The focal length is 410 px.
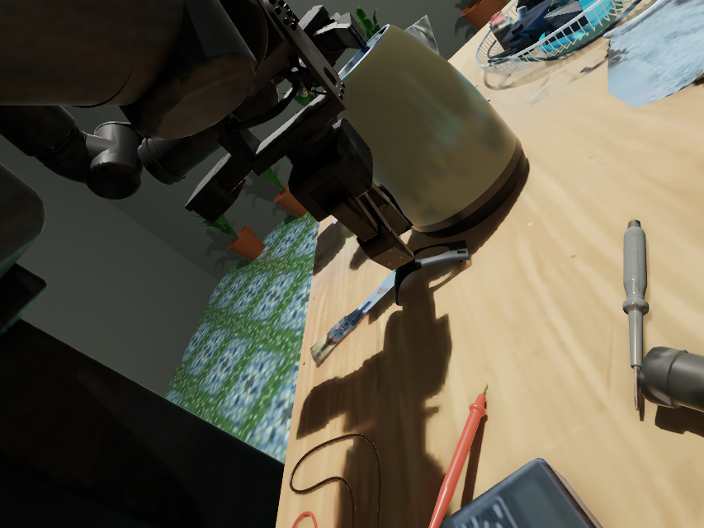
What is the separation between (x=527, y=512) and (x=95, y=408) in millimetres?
487

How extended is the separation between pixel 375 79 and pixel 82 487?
51.3 cm

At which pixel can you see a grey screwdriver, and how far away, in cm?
[634,268], 25.9 cm

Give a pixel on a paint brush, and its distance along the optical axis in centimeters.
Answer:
(326, 345), 48.6 centimeters

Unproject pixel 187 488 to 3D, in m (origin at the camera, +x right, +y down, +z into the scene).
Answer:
(-0.205, 0.281, 0.511)

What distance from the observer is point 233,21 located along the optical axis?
265 millimetres

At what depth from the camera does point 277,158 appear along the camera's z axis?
13.26 inches

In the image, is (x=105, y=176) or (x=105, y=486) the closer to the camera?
(x=105, y=486)

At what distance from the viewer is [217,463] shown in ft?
1.84

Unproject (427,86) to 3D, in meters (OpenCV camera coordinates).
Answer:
(0.070, -0.164, 0.375)

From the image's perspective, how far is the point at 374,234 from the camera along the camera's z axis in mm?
359

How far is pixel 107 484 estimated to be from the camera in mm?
449

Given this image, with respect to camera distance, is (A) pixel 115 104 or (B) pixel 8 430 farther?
(B) pixel 8 430

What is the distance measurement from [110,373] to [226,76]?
1.528 ft

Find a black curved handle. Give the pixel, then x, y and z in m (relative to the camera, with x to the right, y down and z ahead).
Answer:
[453, 245], at (0.104, -0.019, 0.417)

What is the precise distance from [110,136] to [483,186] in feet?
1.92

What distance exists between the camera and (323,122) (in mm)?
314

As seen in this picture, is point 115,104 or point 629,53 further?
point 629,53

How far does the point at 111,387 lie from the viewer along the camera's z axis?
515mm

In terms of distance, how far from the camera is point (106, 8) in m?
0.15
